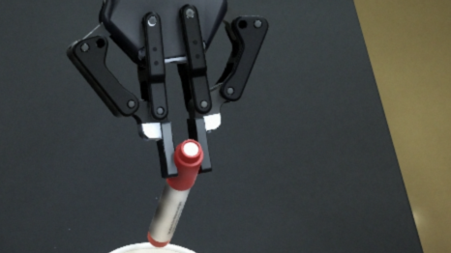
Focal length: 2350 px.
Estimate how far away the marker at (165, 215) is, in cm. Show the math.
True span ≈ 1.7 cm
Edges: (154, 211), (178, 220)
Span in pixels = √((178 - 154)² + (220 - 211)²) = 26 px
Distance from the camera = focal length × true span / span in pixels = 2350 × 1.7 / 26 = 153.7 cm
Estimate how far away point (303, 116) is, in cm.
206.3
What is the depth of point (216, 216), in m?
1.931
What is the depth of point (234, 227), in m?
1.918
